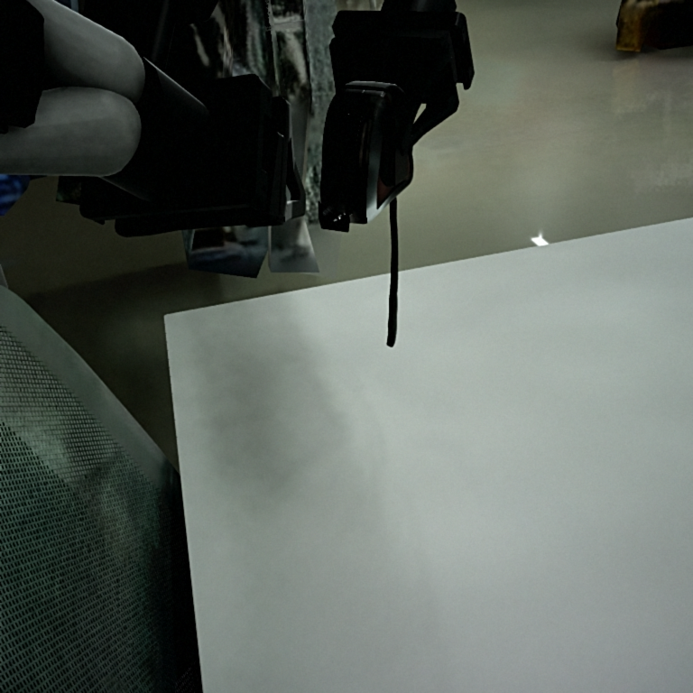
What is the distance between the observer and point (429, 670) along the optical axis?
0.531 metres

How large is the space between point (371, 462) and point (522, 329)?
0.279 m

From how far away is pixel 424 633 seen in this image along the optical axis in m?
0.556

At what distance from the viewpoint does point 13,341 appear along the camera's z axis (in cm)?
61.3

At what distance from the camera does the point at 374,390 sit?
0.814 m

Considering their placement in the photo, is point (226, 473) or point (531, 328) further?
point (531, 328)

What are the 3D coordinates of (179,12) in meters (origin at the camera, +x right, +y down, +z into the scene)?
(-0.083, -0.167, 0.392)

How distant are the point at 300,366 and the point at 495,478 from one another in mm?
270

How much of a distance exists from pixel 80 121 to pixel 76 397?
38.5cm

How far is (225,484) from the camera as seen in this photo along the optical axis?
0.708 m

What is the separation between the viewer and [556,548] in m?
0.614

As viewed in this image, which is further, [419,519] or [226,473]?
[226,473]

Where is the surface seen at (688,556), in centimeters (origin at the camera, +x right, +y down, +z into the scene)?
(26.0, 15.9, 59.7)

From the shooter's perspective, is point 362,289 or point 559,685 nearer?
point 559,685

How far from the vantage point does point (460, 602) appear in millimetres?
577

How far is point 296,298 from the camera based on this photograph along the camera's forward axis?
3.280 feet

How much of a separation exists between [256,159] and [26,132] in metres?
0.104
